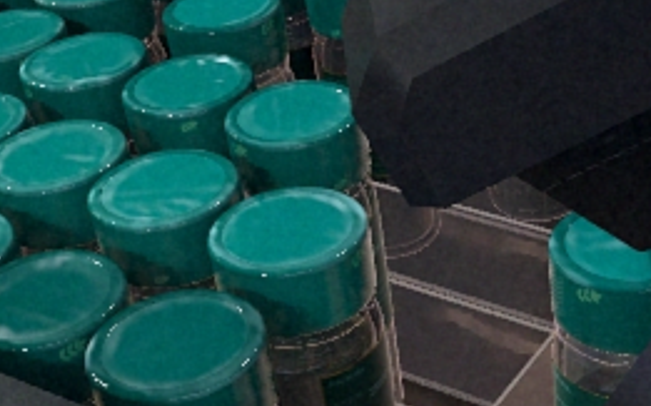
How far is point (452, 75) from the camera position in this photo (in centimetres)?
18.3

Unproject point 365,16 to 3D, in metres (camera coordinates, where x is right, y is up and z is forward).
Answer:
(0.006, 0.028, 0.198)

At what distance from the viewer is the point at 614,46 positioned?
7.14 inches

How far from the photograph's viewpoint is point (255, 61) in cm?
45.1

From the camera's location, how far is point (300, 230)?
0.33 metres

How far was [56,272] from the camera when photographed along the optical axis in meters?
0.33

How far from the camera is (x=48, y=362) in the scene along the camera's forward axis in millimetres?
306

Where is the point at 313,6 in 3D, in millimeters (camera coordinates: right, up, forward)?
(-4, 70, 473)

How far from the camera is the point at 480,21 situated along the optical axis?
18.1cm

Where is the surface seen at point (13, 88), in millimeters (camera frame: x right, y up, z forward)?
(-104, 38, 449)

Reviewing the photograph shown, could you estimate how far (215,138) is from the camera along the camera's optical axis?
400 mm

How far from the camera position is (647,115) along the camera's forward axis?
0.816ft
